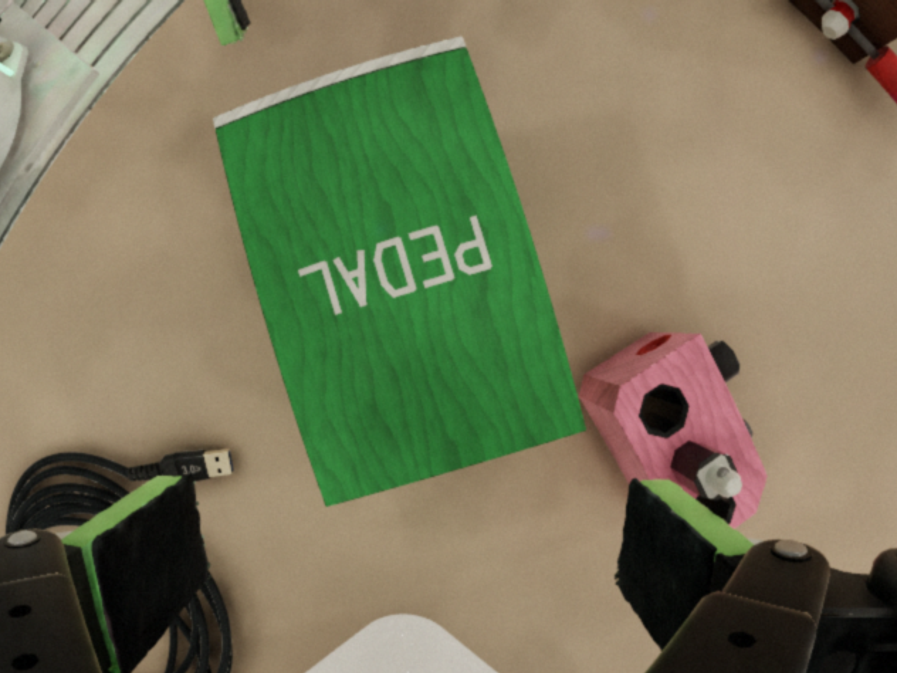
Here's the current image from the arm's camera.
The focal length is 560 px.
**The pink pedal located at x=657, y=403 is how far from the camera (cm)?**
Roughly 22.1 centimeters.

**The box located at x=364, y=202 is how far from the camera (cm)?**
Roughly 13.8 centimeters.

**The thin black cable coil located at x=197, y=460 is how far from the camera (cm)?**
Roughly 24.1 centimeters.

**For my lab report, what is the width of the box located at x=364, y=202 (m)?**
Around 0.073 meters across.

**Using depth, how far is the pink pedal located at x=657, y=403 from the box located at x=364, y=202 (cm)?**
Close to 14.5 centimeters.

